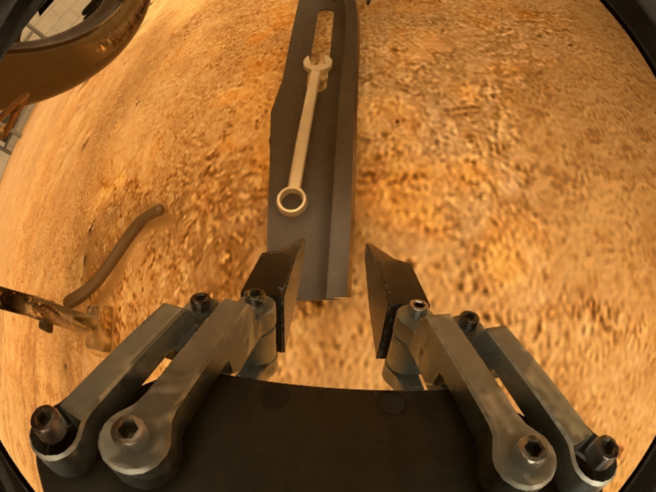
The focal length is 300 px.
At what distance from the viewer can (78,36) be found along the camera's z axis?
230 millimetres

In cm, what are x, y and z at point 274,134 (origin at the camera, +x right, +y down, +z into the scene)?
(-3.6, -7.5, 19.1)

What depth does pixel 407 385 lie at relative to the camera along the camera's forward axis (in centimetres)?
6.9

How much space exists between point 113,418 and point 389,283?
77 millimetres

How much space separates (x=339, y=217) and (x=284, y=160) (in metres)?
0.061

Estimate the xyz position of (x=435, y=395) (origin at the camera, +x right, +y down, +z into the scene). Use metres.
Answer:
(0.019, 0.027, 0.047)

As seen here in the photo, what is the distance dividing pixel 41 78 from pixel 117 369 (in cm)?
40.6

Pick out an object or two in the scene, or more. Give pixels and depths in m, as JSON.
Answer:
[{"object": "silver wrench", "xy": [298, 153], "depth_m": 0.181}]

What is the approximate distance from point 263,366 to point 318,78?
20.4cm

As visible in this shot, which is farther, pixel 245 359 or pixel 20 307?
pixel 20 307

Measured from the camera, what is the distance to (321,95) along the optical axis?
0.201 metres

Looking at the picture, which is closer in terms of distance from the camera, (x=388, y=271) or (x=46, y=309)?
(x=388, y=271)

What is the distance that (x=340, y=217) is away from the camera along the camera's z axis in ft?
0.505

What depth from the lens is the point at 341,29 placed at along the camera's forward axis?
226 mm

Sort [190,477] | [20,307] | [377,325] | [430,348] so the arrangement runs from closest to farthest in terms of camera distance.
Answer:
[190,477] < [430,348] < [377,325] < [20,307]

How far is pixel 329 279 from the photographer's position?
0.145 metres

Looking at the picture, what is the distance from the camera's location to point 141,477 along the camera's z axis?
0.91 inches

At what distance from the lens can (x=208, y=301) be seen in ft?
0.213
